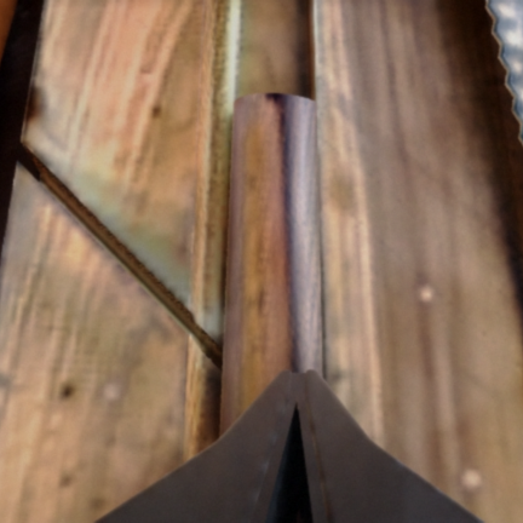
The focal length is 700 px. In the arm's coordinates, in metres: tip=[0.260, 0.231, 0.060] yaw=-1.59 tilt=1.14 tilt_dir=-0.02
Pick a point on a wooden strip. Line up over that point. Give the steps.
Wooden strip: at (282, 207)
Going straight down, the gripper lands at: (297, 397)
Offset right in the picture ≈ -0.003 m
Offset up in the picture ≈ 0.033 m
Picture right, in the arm's axes = (cos(yaw), sin(yaw)) = (cos(-1.59), sin(-1.59)) = (-0.019, -1.000)
Picture up, in the arm's axes = (-sin(yaw), cos(yaw)) = (1.000, -0.019)
Move = offset right · picture right + offset up · picture up = -0.003 · (-0.019, -1.000) + 0.033 · (1.000, -0.019) = (0.033, 0.002) m
Goal = tip + move = (0.260, 0.231) + (0.033, 0.002) = (0.293, 0.233) m
Length of the move = √(0.033² + 0.002²) = 0.033 m
Lined up before the move (within 0.02 m)? 0.033 ≥ 0.02, so no
